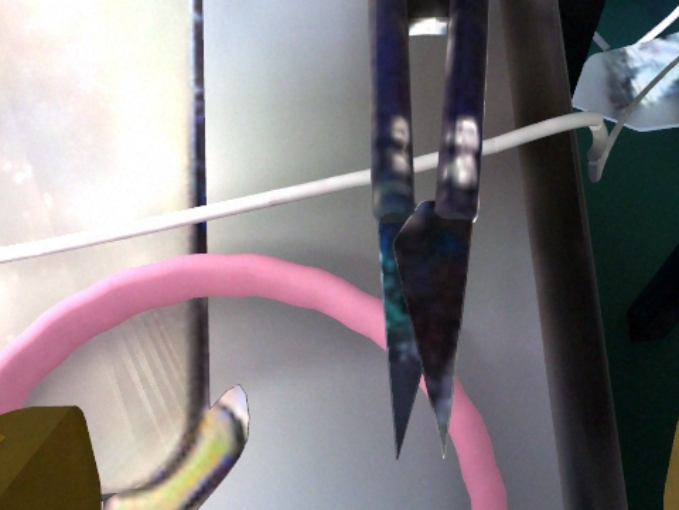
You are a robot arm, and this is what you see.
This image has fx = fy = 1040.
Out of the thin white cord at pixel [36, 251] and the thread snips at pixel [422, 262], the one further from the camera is the thin white cord.
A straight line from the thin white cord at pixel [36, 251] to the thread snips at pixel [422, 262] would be 19.8 cm long.
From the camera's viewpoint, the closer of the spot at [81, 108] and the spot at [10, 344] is the spot at [10, 344].
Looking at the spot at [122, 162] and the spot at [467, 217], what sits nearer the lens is the spot at [467, 217].
